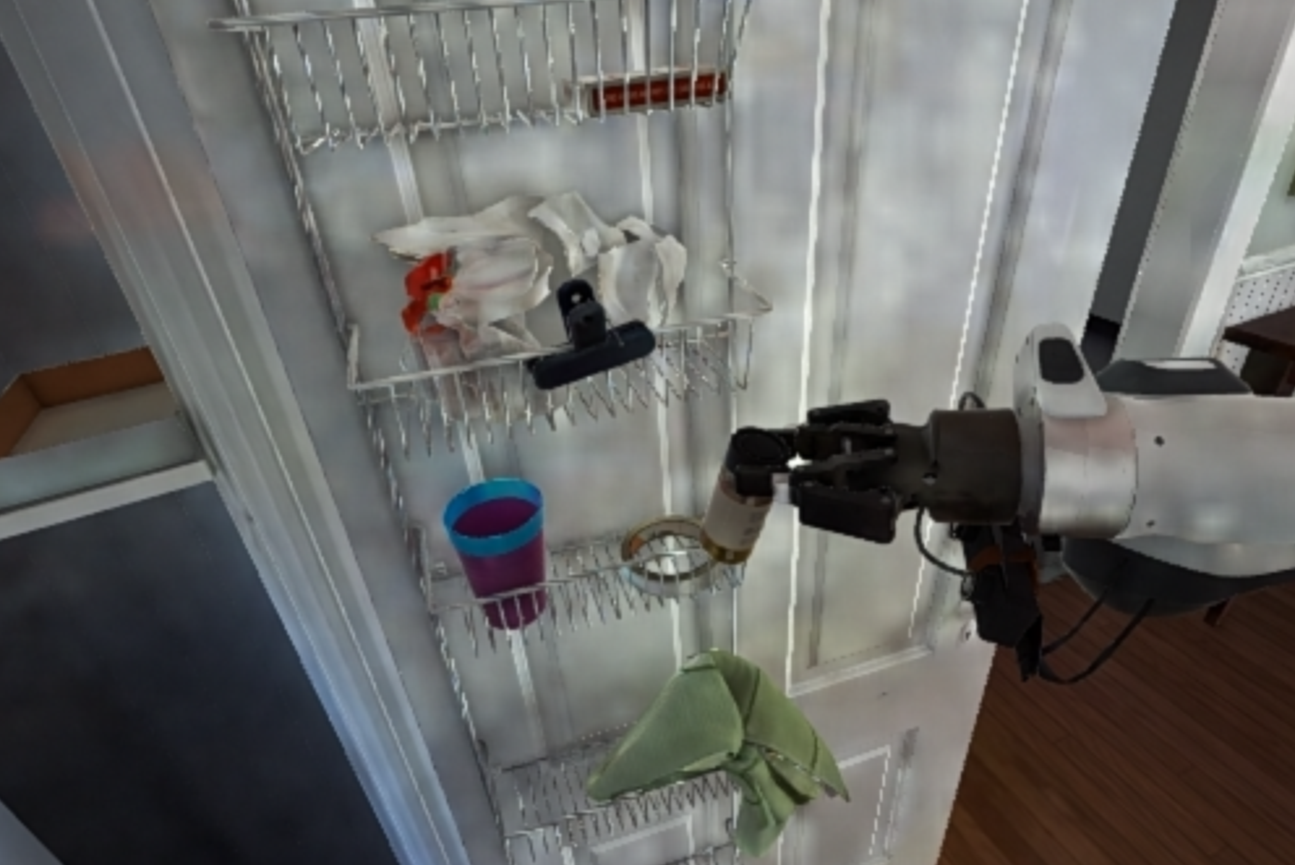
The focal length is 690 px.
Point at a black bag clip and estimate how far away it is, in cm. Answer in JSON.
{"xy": [591, 341], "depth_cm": 43.9}
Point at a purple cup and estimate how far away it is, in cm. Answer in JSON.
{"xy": [479, 529], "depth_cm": 59.2}
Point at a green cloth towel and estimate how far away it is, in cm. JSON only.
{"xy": [706, 709], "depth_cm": 69.2}
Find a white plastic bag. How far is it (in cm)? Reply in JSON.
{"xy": [479, 312], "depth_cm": 44.9}
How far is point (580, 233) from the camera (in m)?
0.501
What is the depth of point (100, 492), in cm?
55.6
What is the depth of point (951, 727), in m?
1.063
